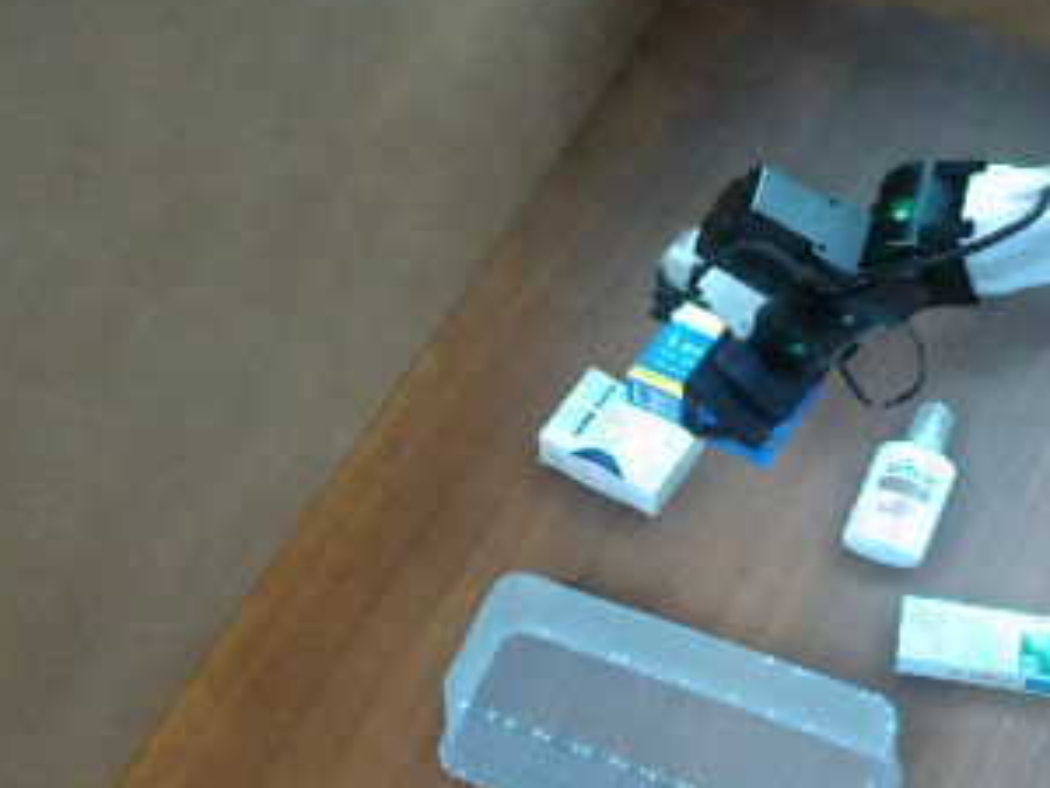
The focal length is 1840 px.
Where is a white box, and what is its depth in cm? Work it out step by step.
Position in the image: (645, 457)
Edges: (560, 408), (675, 486)
Apparent span = sqrt((675 - 560)^2 + (486 - 408)^2) = 139 px
Physical span: about 11.2 cm
Depth = focal length * physical span / apparent span = 1840 * 11.2 / 139 = 148.3 cm
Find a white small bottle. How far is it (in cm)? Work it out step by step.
Position in the image: (883, 506)
Edges: (877, 560), (923, 445)
Apparent span = sqrt((923 - 877)^2 + (560 - 445)^2) = 124 px
Physical span: about 9.9 cm
Depth = focal length * physical span / apparent span = 1840 * 9.9 / 124 = 146.9 cm
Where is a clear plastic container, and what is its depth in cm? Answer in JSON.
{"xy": [635, 730], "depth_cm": 121.7}
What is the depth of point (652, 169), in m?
1.661
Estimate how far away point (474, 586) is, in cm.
140.5
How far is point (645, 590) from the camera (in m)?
1.396
